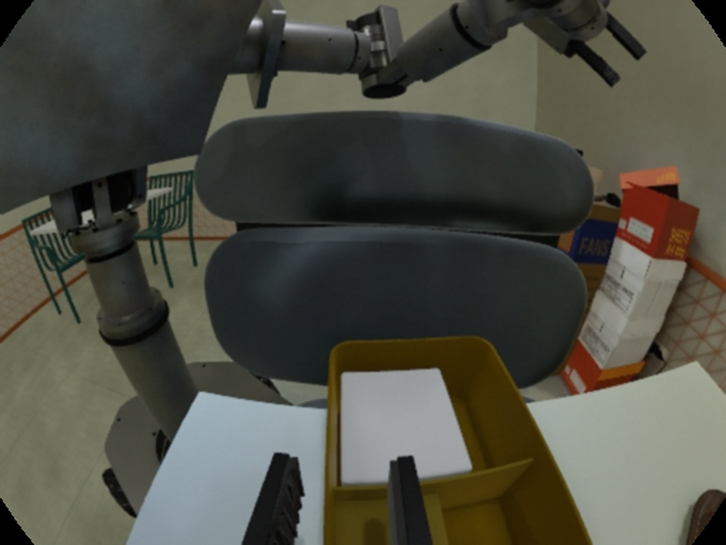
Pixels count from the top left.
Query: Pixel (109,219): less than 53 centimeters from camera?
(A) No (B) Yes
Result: (B)
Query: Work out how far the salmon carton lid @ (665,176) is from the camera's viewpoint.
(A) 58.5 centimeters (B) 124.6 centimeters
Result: (A)
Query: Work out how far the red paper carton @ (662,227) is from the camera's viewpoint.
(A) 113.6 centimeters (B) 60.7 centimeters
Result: (B)
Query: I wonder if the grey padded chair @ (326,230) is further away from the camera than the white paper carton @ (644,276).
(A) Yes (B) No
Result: (B)
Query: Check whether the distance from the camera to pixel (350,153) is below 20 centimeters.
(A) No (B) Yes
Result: (A)
